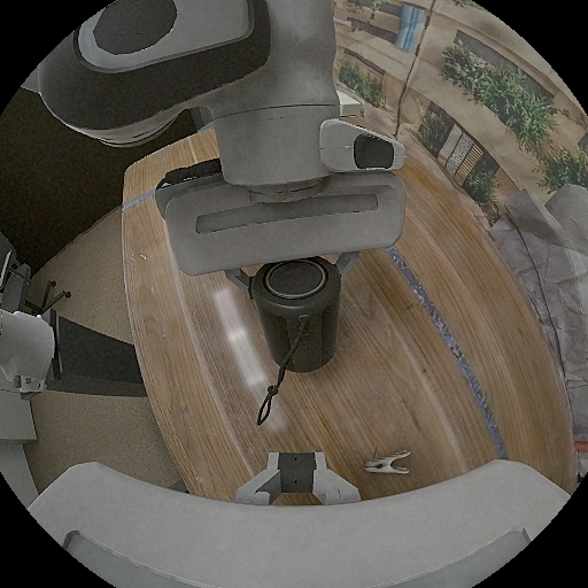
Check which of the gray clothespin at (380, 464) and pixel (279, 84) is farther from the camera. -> gray clothespin at (380, 464)
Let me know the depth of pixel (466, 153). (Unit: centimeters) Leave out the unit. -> 33.7
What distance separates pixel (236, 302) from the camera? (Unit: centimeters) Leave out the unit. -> 35.6
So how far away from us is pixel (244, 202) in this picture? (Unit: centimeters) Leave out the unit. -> 15.7
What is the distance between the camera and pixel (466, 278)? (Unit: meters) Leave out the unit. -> 0.362
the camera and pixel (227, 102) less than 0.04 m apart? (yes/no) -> no
